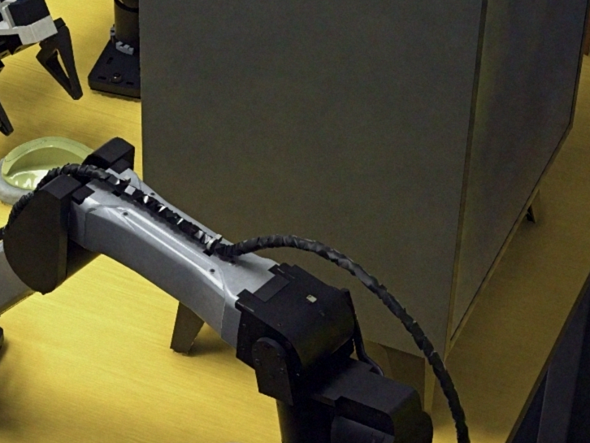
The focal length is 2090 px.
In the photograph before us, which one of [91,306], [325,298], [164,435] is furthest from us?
[91,306]

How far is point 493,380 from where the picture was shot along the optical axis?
211.6 centimetres

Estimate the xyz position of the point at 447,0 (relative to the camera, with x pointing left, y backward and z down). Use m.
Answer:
(-0.124, -1.710, -0.180)

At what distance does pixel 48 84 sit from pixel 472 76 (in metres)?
0.849

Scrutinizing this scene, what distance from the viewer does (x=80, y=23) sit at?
256.9 centimetres

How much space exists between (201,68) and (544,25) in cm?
33.5

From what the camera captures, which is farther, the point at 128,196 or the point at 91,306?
the point at 91,306

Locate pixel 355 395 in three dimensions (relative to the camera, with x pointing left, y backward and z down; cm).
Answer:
(-4.7, -160.8, 13.4)

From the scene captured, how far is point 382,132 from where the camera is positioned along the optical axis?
1.821m

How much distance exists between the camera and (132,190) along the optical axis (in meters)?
1.672

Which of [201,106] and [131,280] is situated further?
[131,280]

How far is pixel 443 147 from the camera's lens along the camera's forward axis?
5.918 ft

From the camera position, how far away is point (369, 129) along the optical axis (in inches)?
71.87

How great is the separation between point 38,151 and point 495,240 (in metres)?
0.544

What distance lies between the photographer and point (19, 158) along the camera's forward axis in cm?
228.5

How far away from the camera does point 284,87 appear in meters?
1.836

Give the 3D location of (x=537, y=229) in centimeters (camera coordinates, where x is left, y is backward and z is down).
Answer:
(-26.6, -229.7, 0.9)

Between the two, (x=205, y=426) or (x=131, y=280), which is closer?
(x=205, y=426)

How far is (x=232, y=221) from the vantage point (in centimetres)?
196.0

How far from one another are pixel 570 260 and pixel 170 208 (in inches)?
27.69

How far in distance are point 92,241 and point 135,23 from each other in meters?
0.806

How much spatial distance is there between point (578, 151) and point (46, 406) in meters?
0.713

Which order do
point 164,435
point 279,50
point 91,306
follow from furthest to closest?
point 91,306
point 164,435
point 279,50
